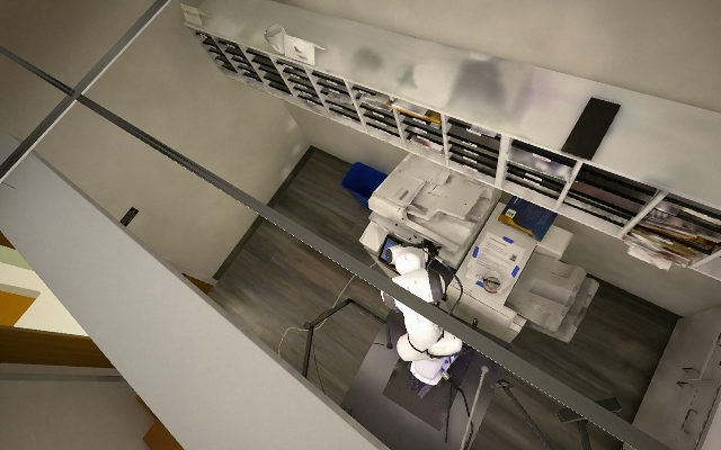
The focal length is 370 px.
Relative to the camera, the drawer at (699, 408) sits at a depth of 1.69m.
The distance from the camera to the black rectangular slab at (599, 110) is 1.23m.
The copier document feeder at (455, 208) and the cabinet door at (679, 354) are 1.61m apart.
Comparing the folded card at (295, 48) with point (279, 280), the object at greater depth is point (279, 280).
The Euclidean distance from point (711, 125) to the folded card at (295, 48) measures 1.58m.
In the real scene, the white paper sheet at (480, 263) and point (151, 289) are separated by 1.59m, point to point.
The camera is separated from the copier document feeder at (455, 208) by 1.87m.
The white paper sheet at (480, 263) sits 1.94m from the camera.
